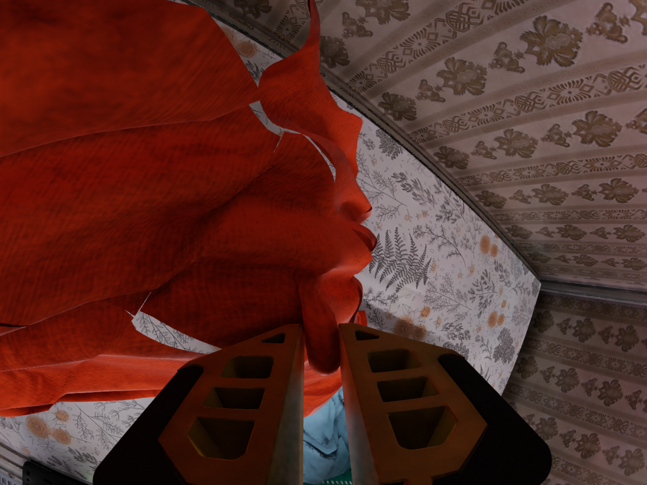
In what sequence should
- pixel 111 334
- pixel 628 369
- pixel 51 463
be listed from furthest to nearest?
pixel 628 369 → pixel 51 463 → pixel 111 334

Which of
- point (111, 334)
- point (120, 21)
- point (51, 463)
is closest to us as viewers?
point (120, 21)

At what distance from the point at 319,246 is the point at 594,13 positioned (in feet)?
1.114

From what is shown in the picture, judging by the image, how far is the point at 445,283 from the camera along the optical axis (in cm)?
54.7

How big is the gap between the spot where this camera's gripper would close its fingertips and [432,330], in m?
0.508

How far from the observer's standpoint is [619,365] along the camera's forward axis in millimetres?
481

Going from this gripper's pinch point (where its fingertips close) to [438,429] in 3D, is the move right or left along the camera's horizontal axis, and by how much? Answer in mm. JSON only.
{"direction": "right", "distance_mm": 22}

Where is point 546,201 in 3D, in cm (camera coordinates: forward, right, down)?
(47.5, 41.2, -7.5)

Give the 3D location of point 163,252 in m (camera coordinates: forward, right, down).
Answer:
(0.063, -0.036, 0.002)

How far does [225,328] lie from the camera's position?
0.082m

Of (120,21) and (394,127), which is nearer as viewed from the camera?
(120,21)

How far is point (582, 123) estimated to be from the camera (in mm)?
284

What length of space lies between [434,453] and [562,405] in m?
0.893

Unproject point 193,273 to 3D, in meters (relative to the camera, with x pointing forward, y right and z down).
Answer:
(0.077, -0.034, 0.008)

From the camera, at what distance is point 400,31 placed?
314mm

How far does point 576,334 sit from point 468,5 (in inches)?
32.53

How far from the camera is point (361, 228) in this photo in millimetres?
142

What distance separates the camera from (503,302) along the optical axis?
25.47 inches

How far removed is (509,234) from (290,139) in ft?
2.438

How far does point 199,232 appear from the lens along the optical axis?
70 millimetres

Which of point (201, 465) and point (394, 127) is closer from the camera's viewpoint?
point (201, 465)

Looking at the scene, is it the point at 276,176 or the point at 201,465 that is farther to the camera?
the point at 276,176

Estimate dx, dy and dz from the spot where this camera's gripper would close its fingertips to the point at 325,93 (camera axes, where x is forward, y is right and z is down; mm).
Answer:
(6, 2, -80)

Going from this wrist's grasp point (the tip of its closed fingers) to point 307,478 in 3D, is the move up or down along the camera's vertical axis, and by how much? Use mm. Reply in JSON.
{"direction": "down", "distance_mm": 337}

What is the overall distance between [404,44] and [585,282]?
771mm

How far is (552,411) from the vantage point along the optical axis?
1.906 feet
